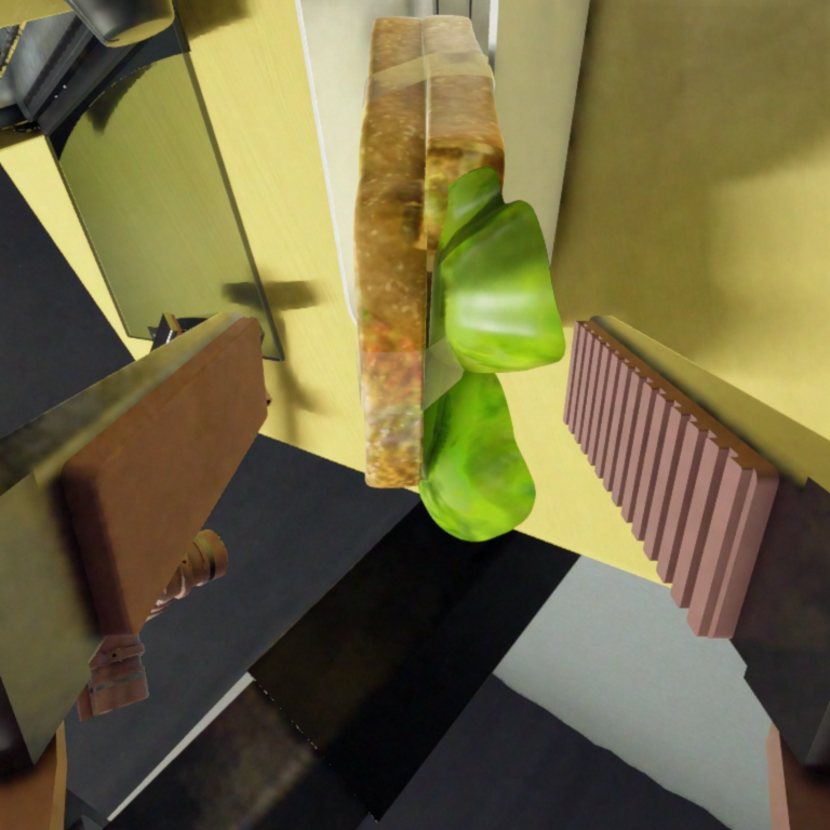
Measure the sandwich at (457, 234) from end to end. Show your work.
Physical span: about 15.1 cm
Edge pixels: (454, 16), (463, 539)
Span in the image = sqrt((463 - 454)^2 + (539 - 16)^2) = 523 px
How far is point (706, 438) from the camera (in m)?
0.06
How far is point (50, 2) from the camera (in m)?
0.20
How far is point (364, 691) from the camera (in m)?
0.48
